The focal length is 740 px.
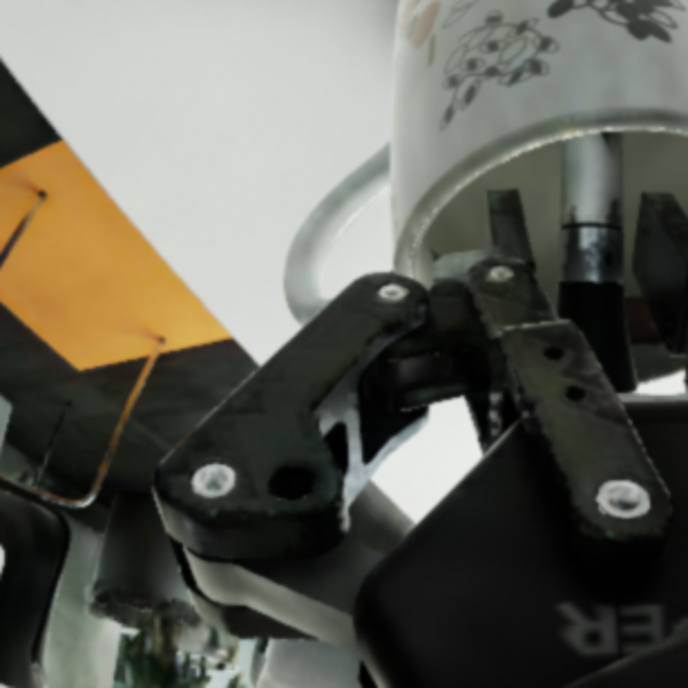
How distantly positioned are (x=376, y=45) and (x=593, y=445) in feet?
0.57

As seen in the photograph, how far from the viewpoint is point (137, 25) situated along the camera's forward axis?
0.22 m

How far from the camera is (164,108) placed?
245mm

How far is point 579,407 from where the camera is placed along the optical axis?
0.282 feet

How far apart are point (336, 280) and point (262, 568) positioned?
23.4cm

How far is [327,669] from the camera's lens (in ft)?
3.25

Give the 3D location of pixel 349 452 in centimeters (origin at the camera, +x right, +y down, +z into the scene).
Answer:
(0.1, 1.6, 11.2)

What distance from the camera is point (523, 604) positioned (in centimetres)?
7.2

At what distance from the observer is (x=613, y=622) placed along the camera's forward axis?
0.07 meters

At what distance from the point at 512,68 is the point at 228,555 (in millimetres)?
93

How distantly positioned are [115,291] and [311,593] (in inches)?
61.59

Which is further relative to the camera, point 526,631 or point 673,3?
point 673,3

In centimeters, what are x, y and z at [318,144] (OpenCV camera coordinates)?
(-1.0, -7.0, 25.3)

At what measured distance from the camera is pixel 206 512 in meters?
0.08

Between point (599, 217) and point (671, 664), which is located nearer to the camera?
point (671, 664)

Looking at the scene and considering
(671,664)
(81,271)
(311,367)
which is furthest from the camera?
(81,271)

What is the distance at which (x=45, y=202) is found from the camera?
1.35 m

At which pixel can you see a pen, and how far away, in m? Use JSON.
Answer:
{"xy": [599, 170], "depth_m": 0.156}
